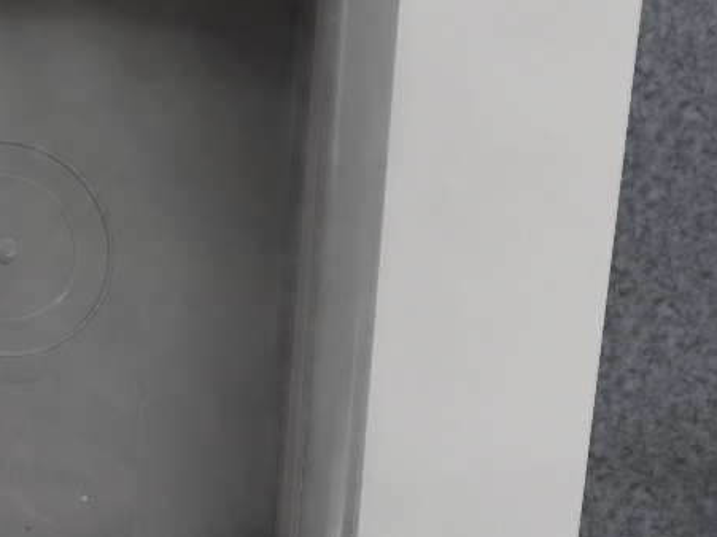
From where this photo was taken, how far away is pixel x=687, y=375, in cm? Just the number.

87.1

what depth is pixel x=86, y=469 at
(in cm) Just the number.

28.2

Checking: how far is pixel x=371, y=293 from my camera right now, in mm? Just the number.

204

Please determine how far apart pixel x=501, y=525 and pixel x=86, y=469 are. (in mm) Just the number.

122

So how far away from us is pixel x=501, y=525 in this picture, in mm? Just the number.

217

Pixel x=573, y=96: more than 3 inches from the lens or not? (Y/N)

Y.

